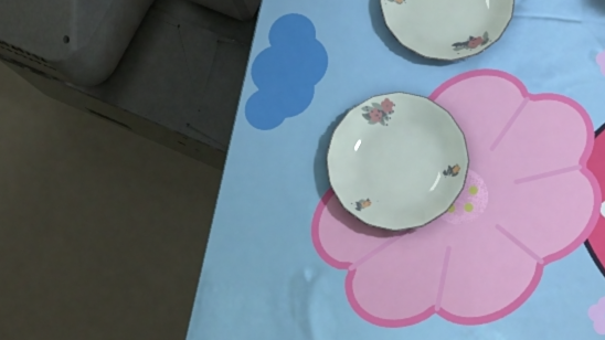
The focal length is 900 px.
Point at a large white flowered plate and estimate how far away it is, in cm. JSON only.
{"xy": [405, 184], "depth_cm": 73.5}
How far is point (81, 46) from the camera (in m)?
1.198
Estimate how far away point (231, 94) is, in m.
1.277
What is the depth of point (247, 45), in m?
1.301
